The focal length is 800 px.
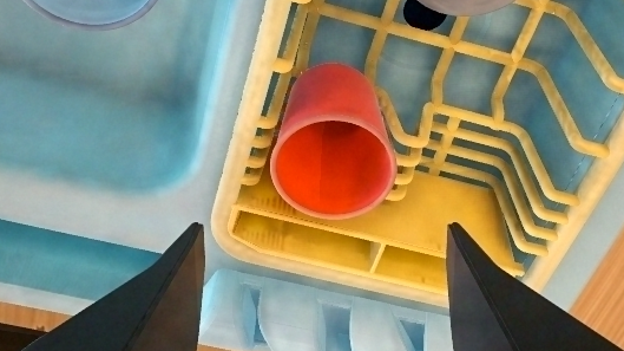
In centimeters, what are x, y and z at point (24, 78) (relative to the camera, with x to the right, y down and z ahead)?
(-11.7, -3.9, 32.9)

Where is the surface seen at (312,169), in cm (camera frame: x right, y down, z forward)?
(0.0, -0.2, 29.9)

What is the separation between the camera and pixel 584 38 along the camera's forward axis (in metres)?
0.281

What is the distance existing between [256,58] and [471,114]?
3.90 inches

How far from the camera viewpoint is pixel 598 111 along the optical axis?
0.932 ft

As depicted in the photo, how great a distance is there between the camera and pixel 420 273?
1.040ft

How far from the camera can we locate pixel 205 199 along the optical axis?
0.298 m

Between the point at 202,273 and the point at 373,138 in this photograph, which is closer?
the point at 202,273

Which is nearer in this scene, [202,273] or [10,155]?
[202,273]

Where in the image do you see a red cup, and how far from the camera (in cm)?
[319,140], 31.3 cm

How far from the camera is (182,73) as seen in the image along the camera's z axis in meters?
0.332

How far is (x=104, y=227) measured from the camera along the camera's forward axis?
1.009ft

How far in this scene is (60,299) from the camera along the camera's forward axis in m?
0.331

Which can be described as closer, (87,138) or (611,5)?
(611,5)

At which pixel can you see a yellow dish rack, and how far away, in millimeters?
(416, 268), 318 millimeters

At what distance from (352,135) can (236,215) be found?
0.056m

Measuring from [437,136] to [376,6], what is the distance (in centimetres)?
6.5

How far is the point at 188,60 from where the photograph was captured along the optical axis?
0.327 m

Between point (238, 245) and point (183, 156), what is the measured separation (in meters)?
0.039
